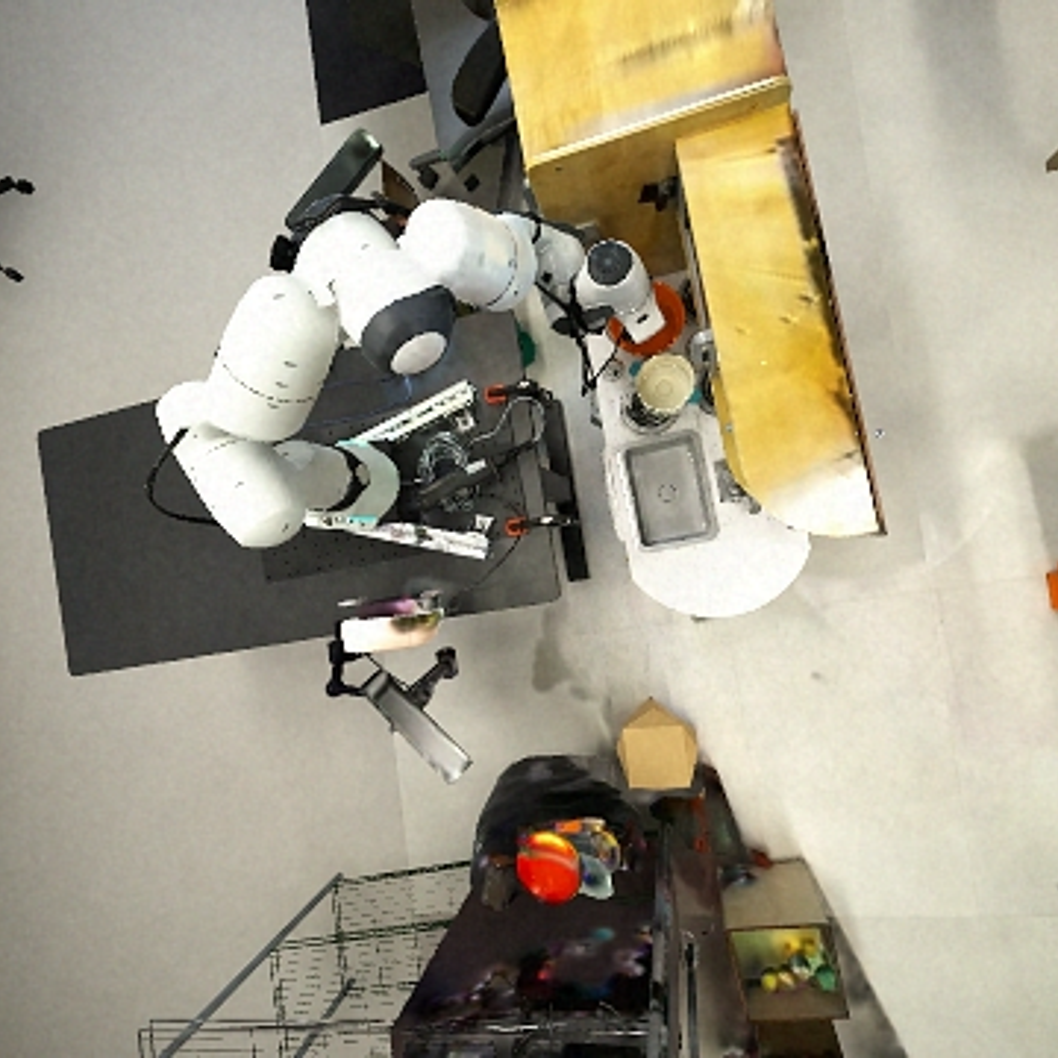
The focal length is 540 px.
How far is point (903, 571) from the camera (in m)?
1.63
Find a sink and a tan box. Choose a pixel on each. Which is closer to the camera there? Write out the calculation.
Sink: pixel (656, 489), depth ≈ 128.4 cm
Tan box: pixel (665, 739), depth ≈ 159.4 cm
Depths: 128.4 < 159.4
Closer: sink
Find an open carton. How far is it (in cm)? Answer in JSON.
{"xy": [768, 900], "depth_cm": 153.4}
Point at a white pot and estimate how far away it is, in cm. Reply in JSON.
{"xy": [656, 383], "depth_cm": 119.7}
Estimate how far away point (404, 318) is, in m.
0.58
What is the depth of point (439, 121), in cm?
138.6
